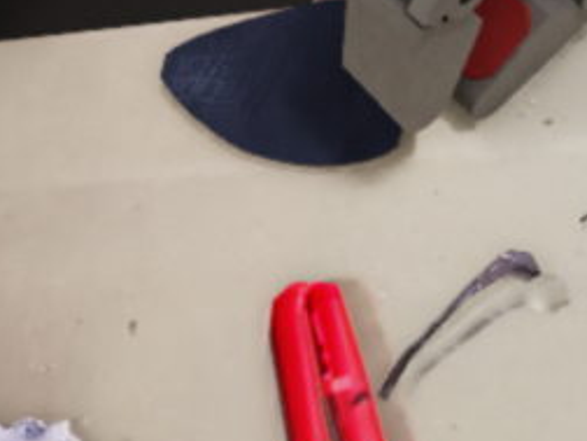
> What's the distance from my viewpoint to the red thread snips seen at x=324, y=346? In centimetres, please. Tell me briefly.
Maybe 33.5 cm.
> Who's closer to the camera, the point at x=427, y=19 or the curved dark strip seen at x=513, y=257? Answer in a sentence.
The point at x=427, y=19 is nearer the lens.
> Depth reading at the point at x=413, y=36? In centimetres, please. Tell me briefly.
Estimated at 29.4 cm.
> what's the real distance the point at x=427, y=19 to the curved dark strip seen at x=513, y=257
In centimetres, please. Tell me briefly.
Around 9.4 cm, point to point.
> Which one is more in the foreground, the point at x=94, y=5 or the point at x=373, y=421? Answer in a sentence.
The point at x=373, y=421 is nearer the lens.
